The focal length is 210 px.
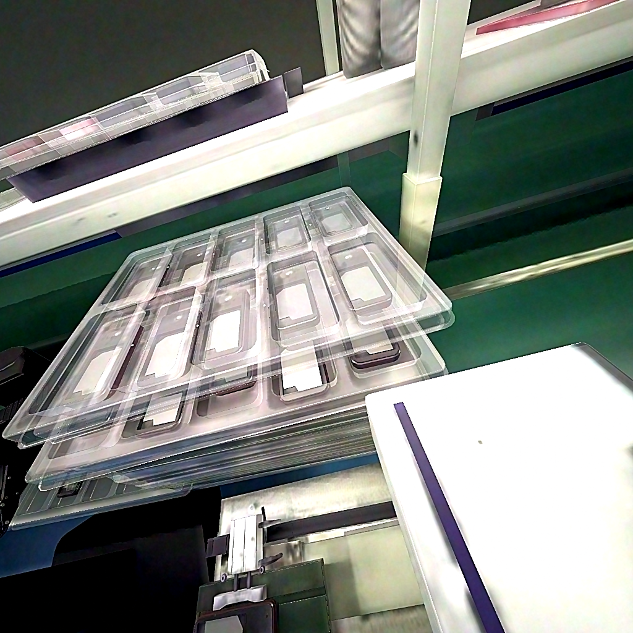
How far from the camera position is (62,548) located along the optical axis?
0.824 metres

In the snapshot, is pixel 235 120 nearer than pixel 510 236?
Yes

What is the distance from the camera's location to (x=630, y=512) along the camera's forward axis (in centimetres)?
9.6

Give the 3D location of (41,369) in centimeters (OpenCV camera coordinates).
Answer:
(-58.0, 11.3, 45.0)

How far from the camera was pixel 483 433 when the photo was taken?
0.413 ft

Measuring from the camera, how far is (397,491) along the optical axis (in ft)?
0.392

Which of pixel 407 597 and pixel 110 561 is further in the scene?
pixel 110 561

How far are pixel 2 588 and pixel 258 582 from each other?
28.85 inches

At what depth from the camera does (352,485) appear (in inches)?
15.45

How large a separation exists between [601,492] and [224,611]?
431 mm

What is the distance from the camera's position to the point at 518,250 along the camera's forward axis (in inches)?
26.51

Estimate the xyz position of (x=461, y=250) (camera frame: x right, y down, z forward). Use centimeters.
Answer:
(49.9, -22.9, 73.4)

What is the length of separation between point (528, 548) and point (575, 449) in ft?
0.185

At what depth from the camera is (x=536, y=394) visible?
0.132 meters

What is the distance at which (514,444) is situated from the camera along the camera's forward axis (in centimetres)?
12.0

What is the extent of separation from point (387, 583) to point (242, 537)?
8.75 inches

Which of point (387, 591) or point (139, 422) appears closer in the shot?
point (139, 422)
